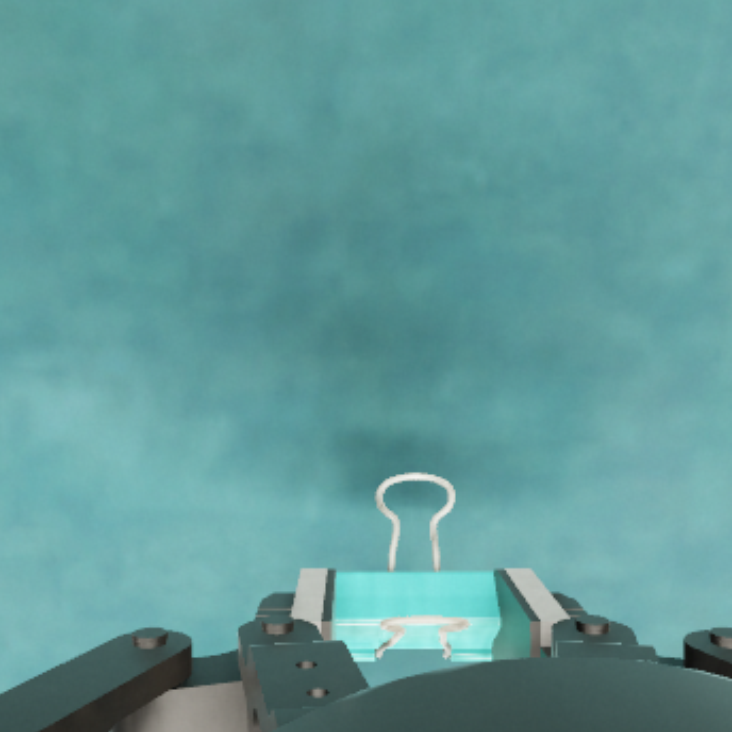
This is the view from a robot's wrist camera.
1. In this picture, how far from the camera is the teal binder clip at (405, 620)? [cm]
~16.3 cm
2. How far apart, point to point, are the teal binder clip at (405, 620) and the spot at (196, 599)? [cm]
~9.1 cm
3. I want to know how far the spot at (679, 250) is from the spot at (724, 296). [cm]
~1.5 cm
4. What's the depth to the spot at (724, 296)? [cm]
~21.9 cm
5. Could you estimate how far the spot at (679, 250) is from the camera? [cm]
~21.5 cm
6. Is the spot at (345, 15) less than 50 cm from the camera?
yep
7. Checking: how far is the spot at (196, 599) from my camera right now? [cm]
~23.9 cm
8. Guess how far the spot at (388, 5) is from the lens. [cm]
~19.8 cm
